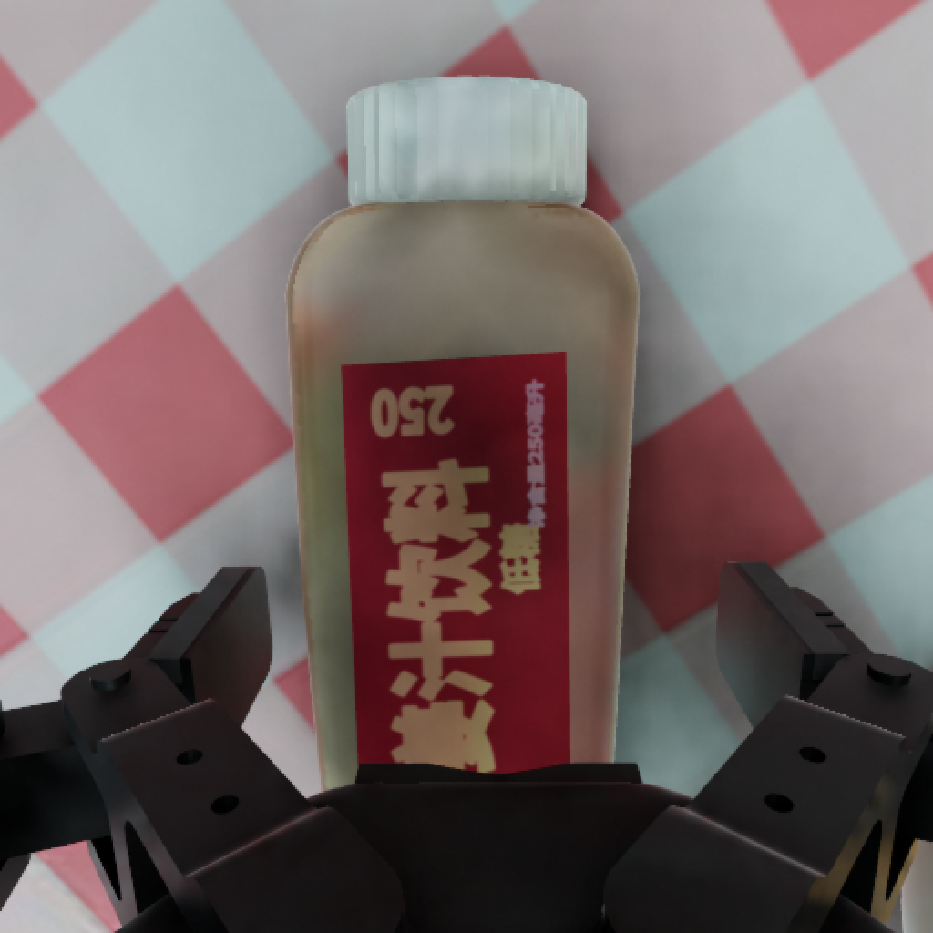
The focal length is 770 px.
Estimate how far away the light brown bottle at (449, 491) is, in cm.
12.8
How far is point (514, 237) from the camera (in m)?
0.12
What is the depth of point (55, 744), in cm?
9.5
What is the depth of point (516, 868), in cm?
6.9
